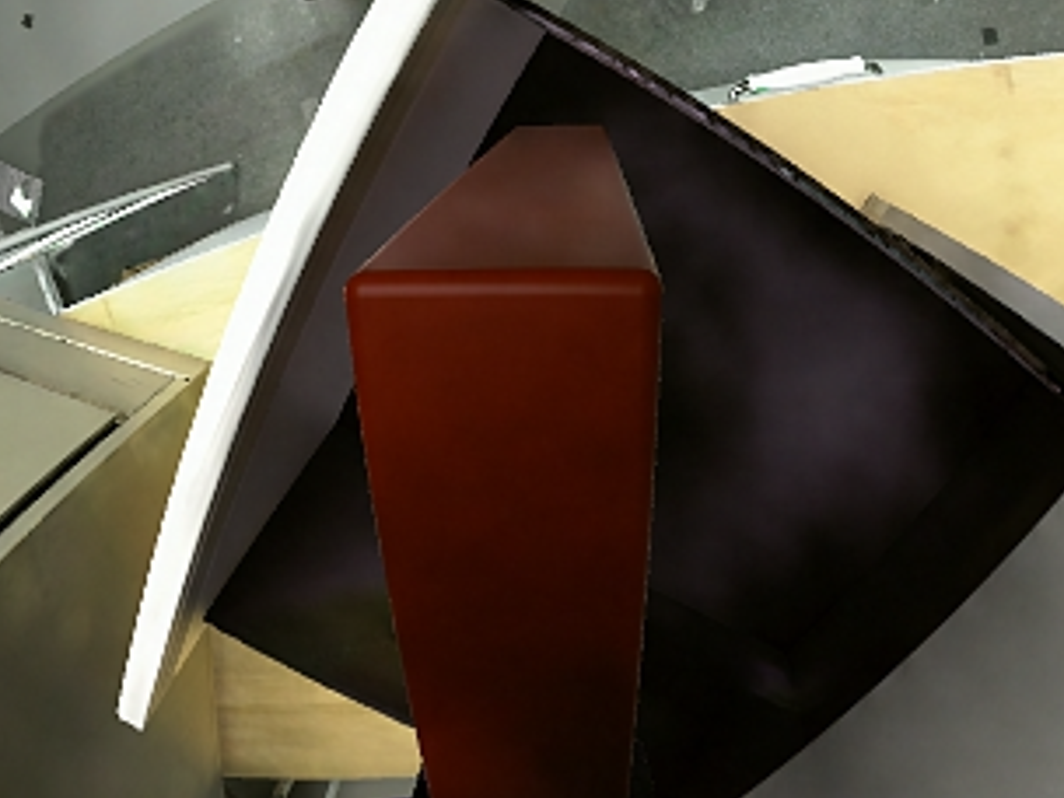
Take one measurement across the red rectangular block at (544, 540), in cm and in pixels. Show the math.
Real size ~ 3.9 cm
Edges: (378, 540), (650, 540)
Size in pixels = 650 - 378 = 272 px
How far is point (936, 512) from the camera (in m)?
0.52
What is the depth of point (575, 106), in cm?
43.5
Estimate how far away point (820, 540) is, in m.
0.56
